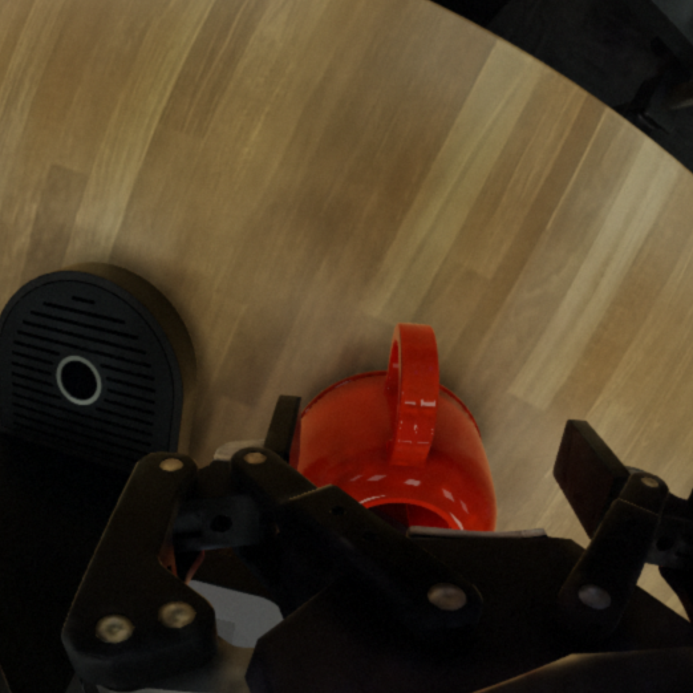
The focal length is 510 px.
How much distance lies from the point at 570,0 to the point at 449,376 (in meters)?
0.98

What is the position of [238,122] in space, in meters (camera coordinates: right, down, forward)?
(-0.052, -0.111, 0.234)

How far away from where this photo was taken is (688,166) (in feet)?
2.96

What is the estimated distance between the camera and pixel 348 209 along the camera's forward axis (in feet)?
0.81

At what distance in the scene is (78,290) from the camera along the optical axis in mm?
230

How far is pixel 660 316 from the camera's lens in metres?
0.26

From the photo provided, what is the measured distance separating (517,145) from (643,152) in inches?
2.90

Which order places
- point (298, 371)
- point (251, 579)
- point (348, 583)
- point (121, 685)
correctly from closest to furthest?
point (121, 685)
point (348, 583)
point (298, 371)
point (251, 579)

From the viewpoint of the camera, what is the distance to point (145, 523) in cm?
8.6

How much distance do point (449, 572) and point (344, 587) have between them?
0.060 ft

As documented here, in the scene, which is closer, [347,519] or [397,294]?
[347,519]

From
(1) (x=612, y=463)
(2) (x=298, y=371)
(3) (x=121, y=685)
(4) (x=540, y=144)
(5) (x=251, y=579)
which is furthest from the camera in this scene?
(5) (x=251, y=579)

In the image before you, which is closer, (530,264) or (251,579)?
(530,264)

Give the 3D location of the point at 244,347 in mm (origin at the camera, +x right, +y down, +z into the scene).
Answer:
(-54, 0, 270)

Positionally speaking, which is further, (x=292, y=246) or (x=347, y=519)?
(x=292, y=246)

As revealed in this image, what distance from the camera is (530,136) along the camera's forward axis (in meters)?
0.23

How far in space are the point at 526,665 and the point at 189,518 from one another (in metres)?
0.08

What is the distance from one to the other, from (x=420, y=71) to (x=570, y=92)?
7.8 centimetres

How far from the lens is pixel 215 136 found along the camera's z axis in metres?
0.24

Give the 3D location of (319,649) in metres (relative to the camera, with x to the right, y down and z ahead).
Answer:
(-0.004, 0.045, 0.067)

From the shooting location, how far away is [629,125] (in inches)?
8.95

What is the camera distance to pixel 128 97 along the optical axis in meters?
0.23

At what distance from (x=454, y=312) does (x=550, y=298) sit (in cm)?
5.3
